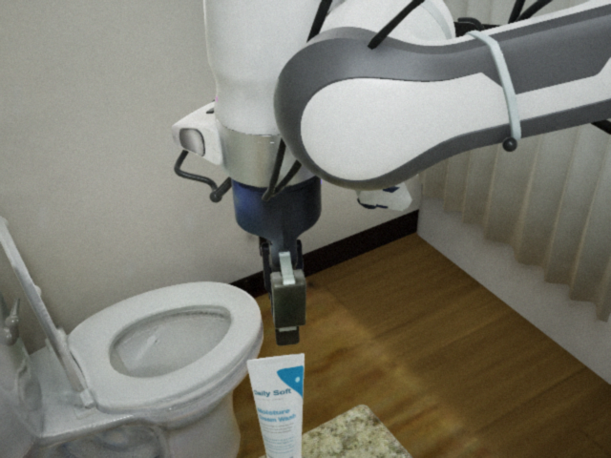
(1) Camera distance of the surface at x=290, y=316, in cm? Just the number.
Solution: 59
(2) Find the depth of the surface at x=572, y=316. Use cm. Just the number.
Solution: 214
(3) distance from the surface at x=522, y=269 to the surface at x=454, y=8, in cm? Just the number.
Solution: 86
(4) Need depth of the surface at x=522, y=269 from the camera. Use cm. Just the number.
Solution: 227
